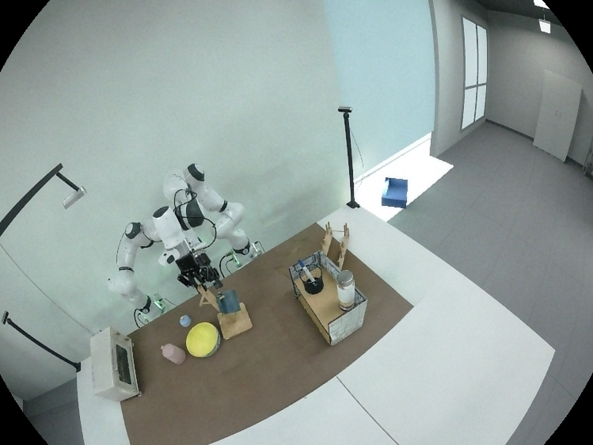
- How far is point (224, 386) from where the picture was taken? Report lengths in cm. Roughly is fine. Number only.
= 79
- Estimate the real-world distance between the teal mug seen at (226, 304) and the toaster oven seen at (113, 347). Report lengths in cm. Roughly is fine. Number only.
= 72
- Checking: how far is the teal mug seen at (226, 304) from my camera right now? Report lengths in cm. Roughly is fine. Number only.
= 90
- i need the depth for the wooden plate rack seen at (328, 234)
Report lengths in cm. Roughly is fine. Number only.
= 124
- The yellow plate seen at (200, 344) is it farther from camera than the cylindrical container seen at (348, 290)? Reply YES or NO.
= YES
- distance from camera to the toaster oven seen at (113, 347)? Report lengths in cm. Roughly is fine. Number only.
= 79
